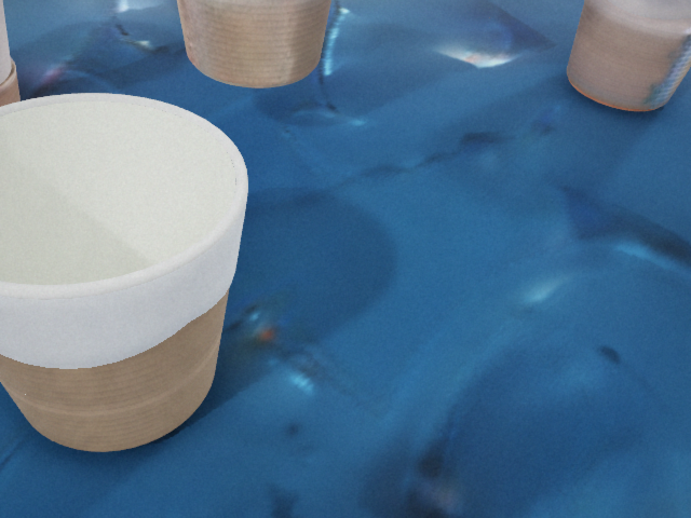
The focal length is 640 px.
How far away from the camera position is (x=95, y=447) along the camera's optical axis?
15.6cm

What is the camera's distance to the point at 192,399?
0.536ft

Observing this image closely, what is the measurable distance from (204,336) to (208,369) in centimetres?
2.0

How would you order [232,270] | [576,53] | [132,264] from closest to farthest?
[232,270], [132,264], [576,53]

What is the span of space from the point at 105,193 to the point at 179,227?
0.070ft

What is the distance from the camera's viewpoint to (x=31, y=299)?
0.358ft

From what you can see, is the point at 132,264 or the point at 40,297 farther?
the point at 132,264

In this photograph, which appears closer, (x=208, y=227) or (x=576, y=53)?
(x=208, y=227)

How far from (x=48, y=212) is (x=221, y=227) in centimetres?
6.7

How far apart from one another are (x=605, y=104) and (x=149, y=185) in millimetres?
256

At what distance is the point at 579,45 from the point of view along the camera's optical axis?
0.33 meters

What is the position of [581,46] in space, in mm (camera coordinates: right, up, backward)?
(122, 109, -329)

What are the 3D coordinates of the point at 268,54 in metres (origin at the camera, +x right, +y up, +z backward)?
(-0.028, 0.073, -0.229)

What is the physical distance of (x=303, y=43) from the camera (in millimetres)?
234

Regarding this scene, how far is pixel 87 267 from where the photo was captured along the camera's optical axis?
0.595 feet

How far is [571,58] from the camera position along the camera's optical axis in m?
0.34

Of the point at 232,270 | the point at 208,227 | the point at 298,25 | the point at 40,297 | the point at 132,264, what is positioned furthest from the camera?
the point at 298,25

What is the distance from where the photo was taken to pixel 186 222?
6.75 inches

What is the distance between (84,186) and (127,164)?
0.51 inches

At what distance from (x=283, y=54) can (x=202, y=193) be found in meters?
0.09

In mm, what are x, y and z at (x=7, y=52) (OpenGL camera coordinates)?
(-131, 80, -247)

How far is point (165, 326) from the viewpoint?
0.13 metres

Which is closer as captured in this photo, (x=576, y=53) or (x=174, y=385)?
(x=174, y=385)
